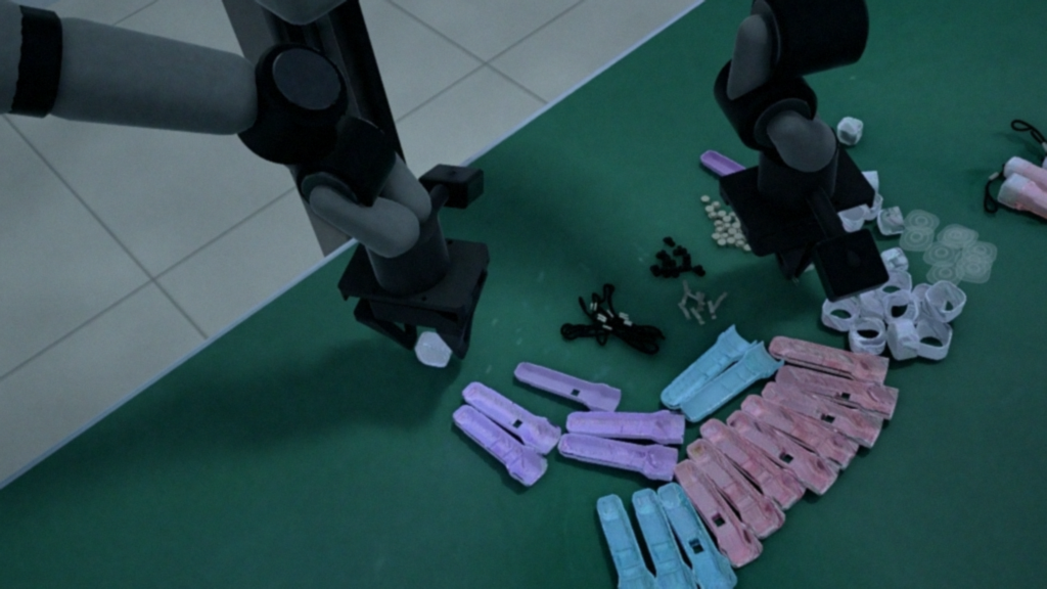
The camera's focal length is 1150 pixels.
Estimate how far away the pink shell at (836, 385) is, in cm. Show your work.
Real span ≈ 9.0 cm
Edge pixels: (779, 367), (895, 405)
Span in pixels = √((895 - 779)² + (405 - 367)²) = 122 px
Distance = focal length · real span / span in pixels = 1150 · 9.0 / 122 = 84.8 cm
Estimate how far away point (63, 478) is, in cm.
93.1
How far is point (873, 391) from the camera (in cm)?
87.3
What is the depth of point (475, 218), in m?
1.058
